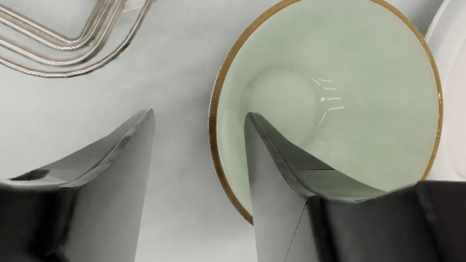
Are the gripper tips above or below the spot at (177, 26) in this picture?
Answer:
Below.
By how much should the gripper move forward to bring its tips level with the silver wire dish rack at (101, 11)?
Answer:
Roughly 29 millimetres.
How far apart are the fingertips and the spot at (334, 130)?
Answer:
Roughly 111 millimetres.
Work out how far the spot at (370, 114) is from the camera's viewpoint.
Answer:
Roughly 206 millimetres.
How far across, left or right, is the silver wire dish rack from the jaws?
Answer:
Left: 41 millimetres.
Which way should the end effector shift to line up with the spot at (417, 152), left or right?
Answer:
Right.
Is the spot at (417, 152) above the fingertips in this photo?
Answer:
No.
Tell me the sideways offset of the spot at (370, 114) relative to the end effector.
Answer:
Right: 98 millimetres.
